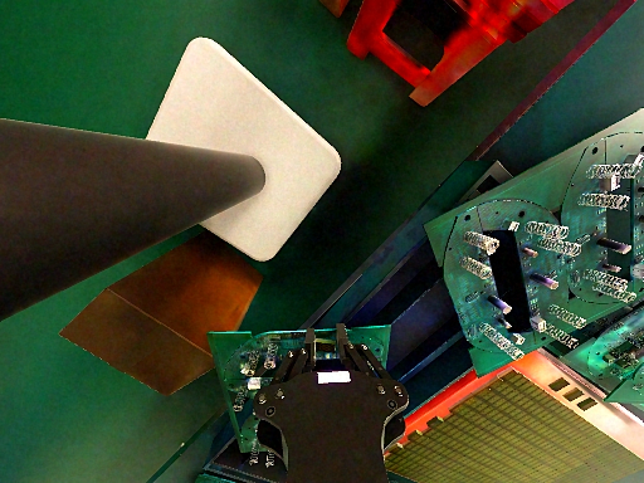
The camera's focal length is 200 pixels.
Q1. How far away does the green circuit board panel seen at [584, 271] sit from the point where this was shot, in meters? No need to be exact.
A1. 0.17 m

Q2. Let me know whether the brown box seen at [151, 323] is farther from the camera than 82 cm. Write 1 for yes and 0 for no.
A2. 0

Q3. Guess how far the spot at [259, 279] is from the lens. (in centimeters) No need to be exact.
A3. 100 cm

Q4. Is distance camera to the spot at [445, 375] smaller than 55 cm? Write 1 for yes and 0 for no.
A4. 1

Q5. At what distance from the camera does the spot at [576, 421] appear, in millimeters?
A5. 262 mm

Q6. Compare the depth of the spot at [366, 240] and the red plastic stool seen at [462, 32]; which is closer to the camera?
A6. the red plastic stool seen at [462, 32]

